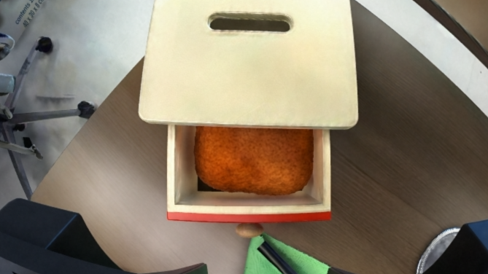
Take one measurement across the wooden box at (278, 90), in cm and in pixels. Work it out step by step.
Real size ≈ 14.8 cm
Opposite edges: (140, 90), (357, 90)
Size in pixels = 357 - 140 = 217 px
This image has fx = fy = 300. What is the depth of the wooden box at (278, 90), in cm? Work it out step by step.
Depth = focal length · real size / size in pixels = 300 · 14.8 / 217 = 20.5 cm
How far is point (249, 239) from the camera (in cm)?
27.5
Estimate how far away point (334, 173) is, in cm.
29.3
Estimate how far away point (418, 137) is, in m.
0.304
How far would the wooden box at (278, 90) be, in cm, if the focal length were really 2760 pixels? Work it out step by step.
Depth = focal length · real size / size in pixels = 2760 · 14.8 / 217 = 188.2 cm
